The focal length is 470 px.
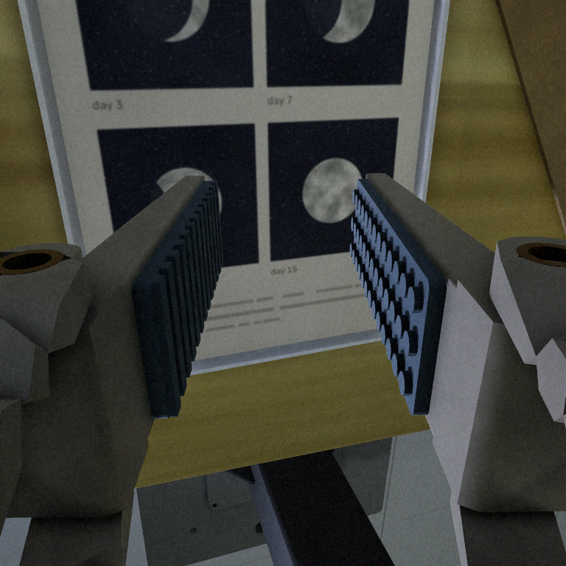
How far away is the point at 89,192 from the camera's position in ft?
0.615

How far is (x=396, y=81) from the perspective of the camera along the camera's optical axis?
0.681ft

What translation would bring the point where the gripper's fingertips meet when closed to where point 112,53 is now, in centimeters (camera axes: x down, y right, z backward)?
(-7.0, -6.3, -6.7)

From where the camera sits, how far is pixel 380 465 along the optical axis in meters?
0.972

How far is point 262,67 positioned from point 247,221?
0.209ft

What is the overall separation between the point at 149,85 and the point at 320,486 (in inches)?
24.99

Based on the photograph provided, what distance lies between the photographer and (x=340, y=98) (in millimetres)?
203

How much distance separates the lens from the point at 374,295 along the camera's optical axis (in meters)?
0.081

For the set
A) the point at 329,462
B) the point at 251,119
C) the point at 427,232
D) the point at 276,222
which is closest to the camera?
the point at 427,232

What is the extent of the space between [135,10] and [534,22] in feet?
0.596

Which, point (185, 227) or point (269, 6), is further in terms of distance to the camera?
point (269, 6)

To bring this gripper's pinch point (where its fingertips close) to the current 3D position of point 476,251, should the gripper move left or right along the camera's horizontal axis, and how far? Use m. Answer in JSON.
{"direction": "right", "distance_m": 0.023}

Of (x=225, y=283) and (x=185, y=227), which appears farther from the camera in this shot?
(x=225, y=283)

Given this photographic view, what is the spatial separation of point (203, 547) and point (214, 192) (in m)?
0.982

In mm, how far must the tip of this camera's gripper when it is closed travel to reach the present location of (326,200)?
121

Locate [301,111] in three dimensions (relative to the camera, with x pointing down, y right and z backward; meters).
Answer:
(-0.073, 0.008, -0.200)

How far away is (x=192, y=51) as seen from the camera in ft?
0.587

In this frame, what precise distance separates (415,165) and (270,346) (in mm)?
115

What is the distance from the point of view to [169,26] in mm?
173

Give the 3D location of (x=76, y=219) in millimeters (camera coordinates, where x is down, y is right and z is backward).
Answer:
(-26, -84, -192)

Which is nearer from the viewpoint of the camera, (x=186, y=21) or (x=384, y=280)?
(x=384, y=280)

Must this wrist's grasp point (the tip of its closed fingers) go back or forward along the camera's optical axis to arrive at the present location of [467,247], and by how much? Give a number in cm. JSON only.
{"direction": "back", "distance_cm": 4.5}

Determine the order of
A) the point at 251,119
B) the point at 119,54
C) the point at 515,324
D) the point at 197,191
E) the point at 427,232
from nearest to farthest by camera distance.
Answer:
the point at 515,324 → the point at 427,232 → the point at 197,191 → the point at 119,54 → the point at 251,119

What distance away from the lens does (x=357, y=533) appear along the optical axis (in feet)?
2.015

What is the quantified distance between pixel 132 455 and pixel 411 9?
210mm

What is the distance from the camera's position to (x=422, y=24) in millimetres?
201

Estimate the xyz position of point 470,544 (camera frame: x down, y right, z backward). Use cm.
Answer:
(2.6, 1.9, -4.7)
